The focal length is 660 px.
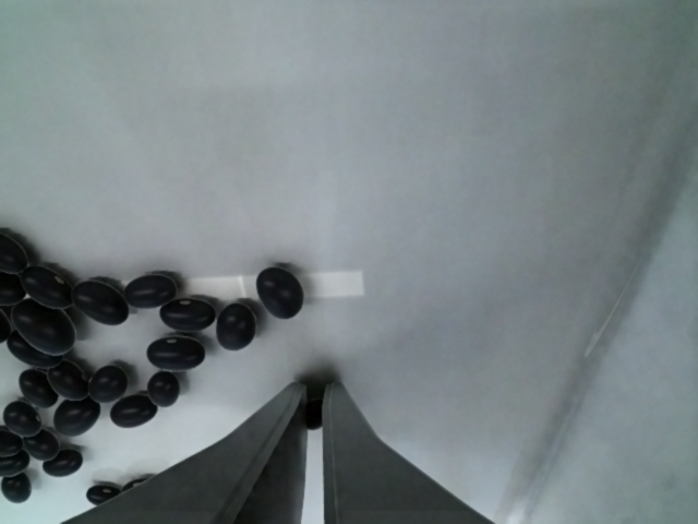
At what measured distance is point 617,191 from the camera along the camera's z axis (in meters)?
0.09

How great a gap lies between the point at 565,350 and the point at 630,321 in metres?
0.01

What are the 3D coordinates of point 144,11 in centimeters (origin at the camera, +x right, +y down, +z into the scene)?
(-2.2, -2.7, 7.2)

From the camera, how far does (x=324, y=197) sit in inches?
3.46

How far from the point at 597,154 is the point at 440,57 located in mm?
24

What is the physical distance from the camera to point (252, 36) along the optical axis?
0.240 ft

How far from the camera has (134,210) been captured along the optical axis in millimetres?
90

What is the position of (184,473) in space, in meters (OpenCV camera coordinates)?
(-0.016, 0.021, 0.064)

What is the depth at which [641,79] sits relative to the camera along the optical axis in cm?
7.6

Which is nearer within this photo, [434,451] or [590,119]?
[590,119]

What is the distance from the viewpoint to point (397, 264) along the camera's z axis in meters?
0.10

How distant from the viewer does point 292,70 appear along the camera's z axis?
0.08 metres

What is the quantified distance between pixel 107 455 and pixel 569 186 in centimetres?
10.2

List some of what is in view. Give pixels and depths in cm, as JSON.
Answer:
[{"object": "black bean", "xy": [277, 289], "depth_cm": 9.3}]

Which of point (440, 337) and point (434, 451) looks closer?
point (440, 337)

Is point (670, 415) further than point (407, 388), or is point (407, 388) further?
point (407, 388)

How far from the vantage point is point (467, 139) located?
81 millimetres
